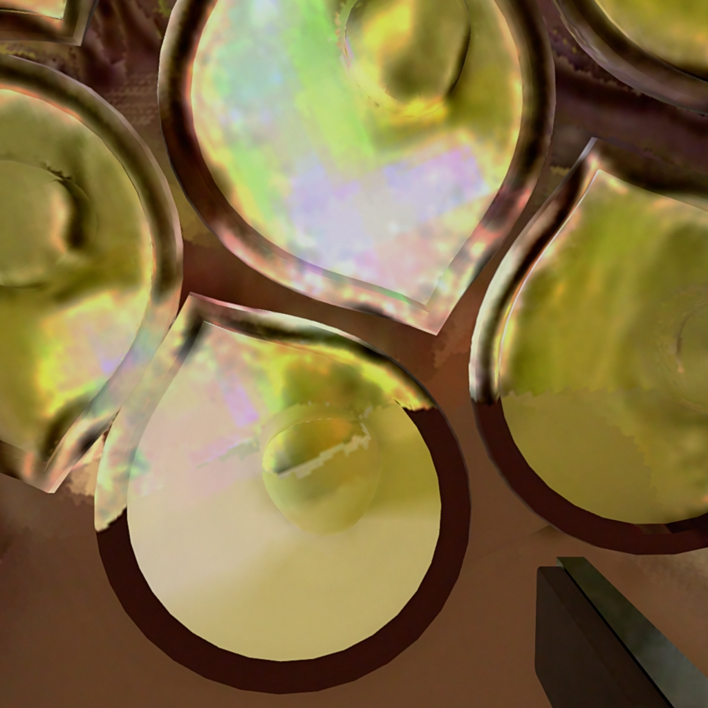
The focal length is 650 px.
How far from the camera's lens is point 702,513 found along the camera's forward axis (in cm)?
12.4

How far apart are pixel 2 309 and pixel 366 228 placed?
0.220ft

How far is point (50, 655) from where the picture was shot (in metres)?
0.13

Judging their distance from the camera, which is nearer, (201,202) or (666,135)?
(201,202)

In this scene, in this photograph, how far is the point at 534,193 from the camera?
142mm

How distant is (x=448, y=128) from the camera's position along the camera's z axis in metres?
0.12

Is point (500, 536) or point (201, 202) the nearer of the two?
point (201, 202)

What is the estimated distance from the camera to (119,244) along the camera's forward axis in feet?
0.38

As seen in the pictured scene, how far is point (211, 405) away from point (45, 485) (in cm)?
3.2

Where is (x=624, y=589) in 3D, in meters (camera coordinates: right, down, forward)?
(0.052, 0.045, 0.125)

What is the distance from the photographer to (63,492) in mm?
146

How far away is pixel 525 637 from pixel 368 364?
0.06 metres

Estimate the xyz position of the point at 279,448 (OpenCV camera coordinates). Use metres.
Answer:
(-0.013, 0.016, 0.112)

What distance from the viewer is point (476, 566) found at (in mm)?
147

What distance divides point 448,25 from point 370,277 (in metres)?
0.04

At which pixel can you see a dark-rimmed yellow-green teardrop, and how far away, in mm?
(247, 504), 122 mm

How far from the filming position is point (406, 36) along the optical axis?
0.342 ft
